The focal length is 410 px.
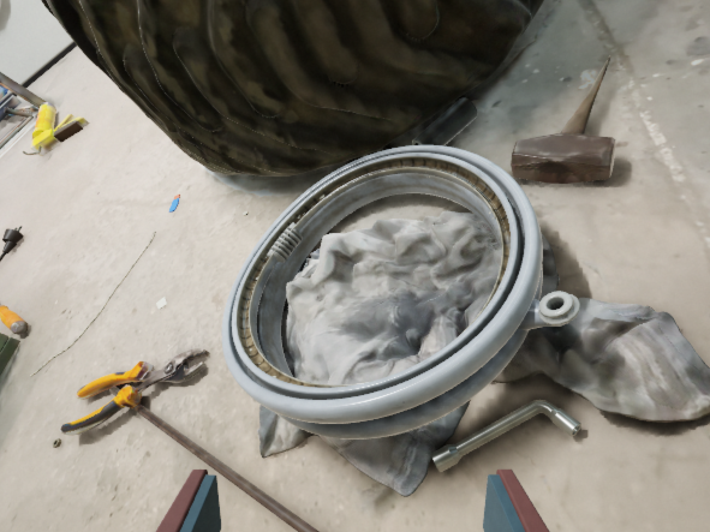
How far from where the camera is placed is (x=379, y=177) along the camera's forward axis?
51.5cm

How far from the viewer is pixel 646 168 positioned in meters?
0.427

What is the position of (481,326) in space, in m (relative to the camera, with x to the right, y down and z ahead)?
(0.094, 0.044, 0.308)

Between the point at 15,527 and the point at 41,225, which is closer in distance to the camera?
the point at 15,527

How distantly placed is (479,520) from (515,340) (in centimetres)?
14.5

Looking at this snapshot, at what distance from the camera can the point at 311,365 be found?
43.5 centimetres

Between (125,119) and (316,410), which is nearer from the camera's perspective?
(316,410)

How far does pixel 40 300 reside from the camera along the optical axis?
799mm

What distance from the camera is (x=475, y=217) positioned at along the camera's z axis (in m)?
0.462

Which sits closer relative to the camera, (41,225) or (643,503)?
(643,503)

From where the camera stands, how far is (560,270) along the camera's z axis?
0.407 meters

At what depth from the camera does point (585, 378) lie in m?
0.342

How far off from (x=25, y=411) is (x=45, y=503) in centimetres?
18.1

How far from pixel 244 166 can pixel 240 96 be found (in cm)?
13.8

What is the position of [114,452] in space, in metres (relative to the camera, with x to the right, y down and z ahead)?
(-0.301, 0.233, 0.516)

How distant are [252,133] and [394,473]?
1.478 ft

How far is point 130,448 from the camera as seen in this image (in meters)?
0.509
